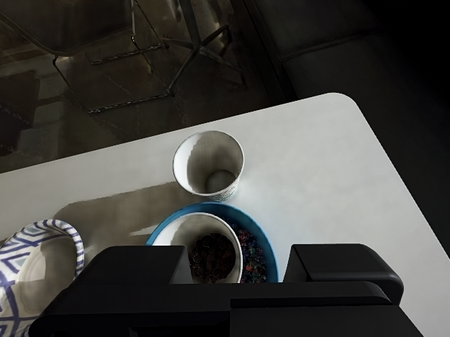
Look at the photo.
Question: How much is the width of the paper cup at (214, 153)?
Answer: 8.9 centimetres

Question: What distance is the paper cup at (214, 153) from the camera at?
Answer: 31.2 centimetres

